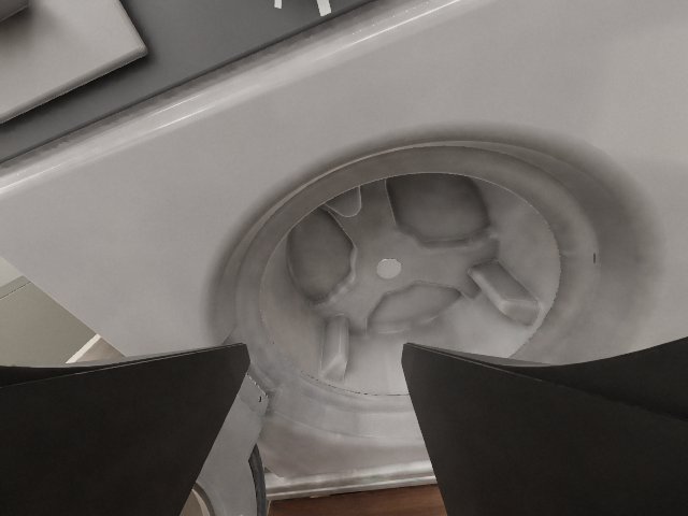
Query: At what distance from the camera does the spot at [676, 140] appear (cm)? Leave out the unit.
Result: 8.9
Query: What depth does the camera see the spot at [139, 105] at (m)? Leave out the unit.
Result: 0.098
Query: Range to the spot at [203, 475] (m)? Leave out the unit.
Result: 0.142
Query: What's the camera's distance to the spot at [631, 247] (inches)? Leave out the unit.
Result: 4.8
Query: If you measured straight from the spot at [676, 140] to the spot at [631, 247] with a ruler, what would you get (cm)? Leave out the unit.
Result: 5.6
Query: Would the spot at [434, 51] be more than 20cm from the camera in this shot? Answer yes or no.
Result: no
